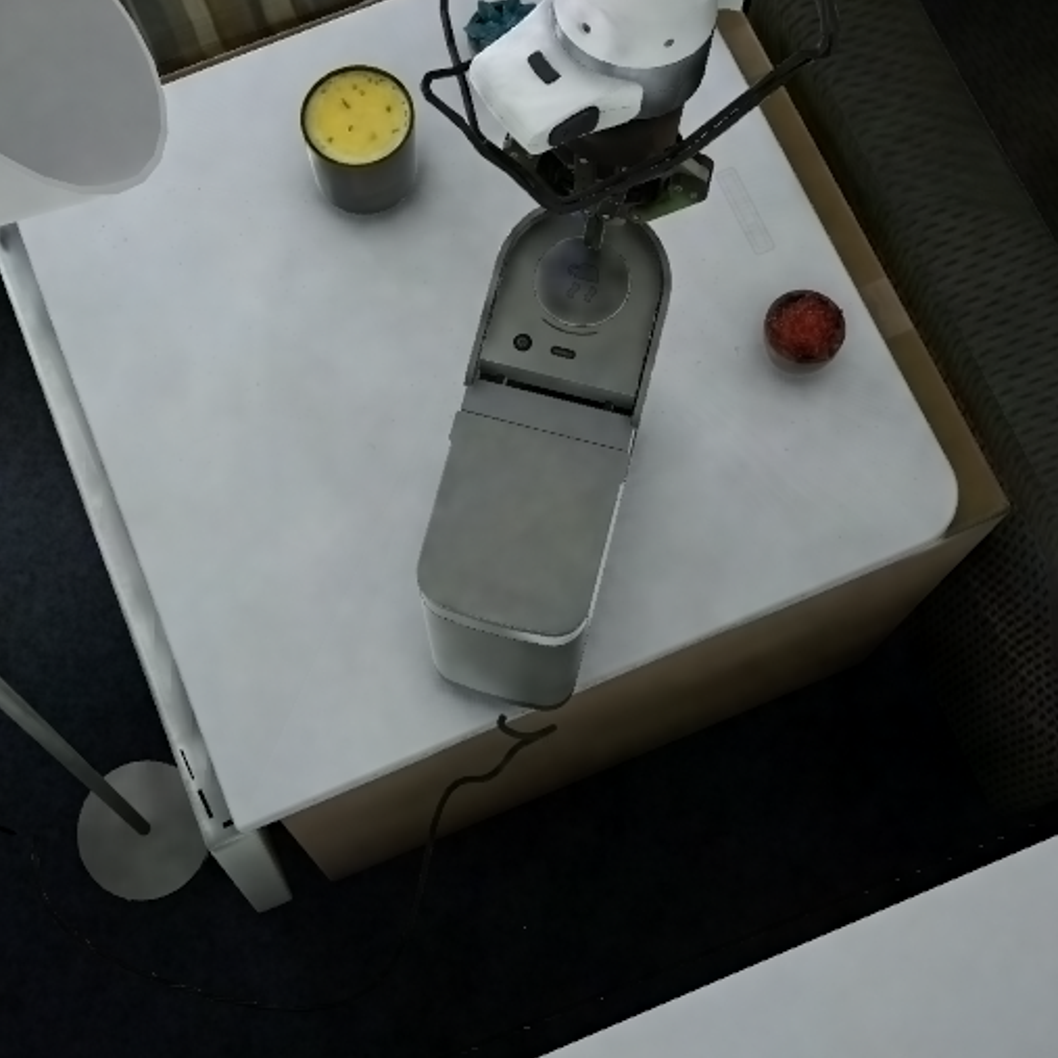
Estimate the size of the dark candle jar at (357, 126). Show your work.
Real size ~ 12.6 cm
Edge pixels: (355, 65), (362, 214)
Size in pixels = sqrt((362 - 355)**2 + (214 - 65)**2) = 149 px
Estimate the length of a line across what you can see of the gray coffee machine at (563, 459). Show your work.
Real size ~ 11.2 cm
Edge pixels: (451, 431), (625, 475)
Size in pixels = sqrt((625 - 451)**2 + (475 - 431)**2) = 179 px
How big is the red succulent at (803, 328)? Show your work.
Real size ~ 6.5 cm
Edge pixels: (803, 290), (803, 375)
Size in pixels = 375 - 290 = 85 px
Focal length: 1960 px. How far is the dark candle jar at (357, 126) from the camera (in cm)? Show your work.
Distance from the camera = focal length * real size / size in pixels = 1960 * 12.6 / 149 = 165.7 cm
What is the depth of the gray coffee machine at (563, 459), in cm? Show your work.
Distance from the camera = focal length * real size / size in pixels = 1960 * 11.2 / 179 = 122.6 cm
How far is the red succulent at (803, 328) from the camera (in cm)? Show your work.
Distance from the camera = focal length * real size / size in pixels = 1960 * 6.5 / 85 = 149.9 cm
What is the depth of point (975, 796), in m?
2.064
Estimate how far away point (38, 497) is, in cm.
224.2
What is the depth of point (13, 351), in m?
2.310
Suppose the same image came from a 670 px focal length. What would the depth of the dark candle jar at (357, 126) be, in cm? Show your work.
Distance from the camera = focal length * real size / size in pixels = 670 * 12.6 / 149 = 56.7 cm
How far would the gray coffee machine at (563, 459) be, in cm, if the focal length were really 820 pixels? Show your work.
Distance from the camera = focal length * real size / size in pixels = 820 * 11.2 / 179 = 51.3 cm
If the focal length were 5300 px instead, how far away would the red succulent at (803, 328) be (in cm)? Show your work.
Distance from the camera = focal length * real size / size in pixels = 5300 * 6.5 / 85 = 405.3 cm
